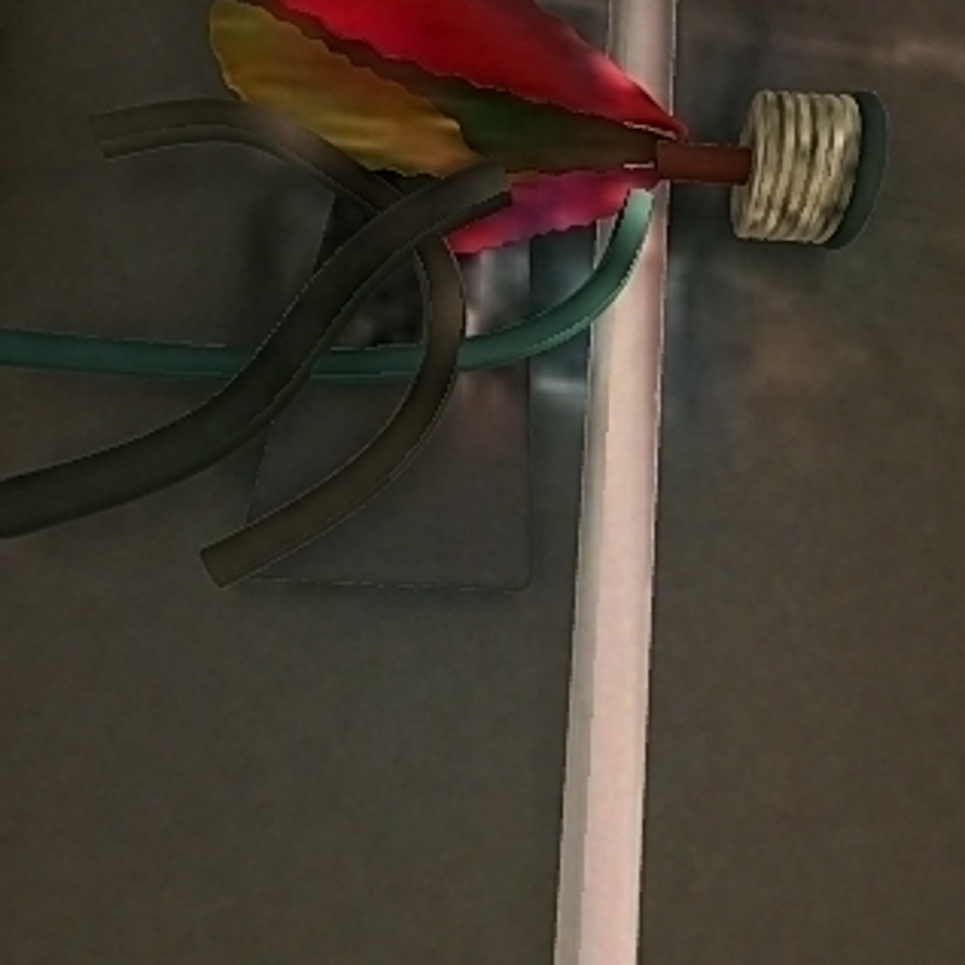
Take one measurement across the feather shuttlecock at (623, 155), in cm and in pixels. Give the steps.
Real size ≈ 18.3 cm
Opposite edges: (213, 3), (852, 241)
Apparent size = √((852 - 213)² + (241 - 3)²) = 682 px
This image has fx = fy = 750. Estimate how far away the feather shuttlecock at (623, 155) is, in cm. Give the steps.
Distance from the camera = focal length × real size / apparent size = 750 × 18.3 / 682 = 20.1 cm
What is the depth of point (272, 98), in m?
0.20
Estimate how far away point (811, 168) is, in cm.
19.6
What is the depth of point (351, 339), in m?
0.20
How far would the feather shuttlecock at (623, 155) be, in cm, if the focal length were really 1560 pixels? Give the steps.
Distance from the camera = focal length × real size / apparent size = 1560 × 18.3 / 682 = 41.9 cm
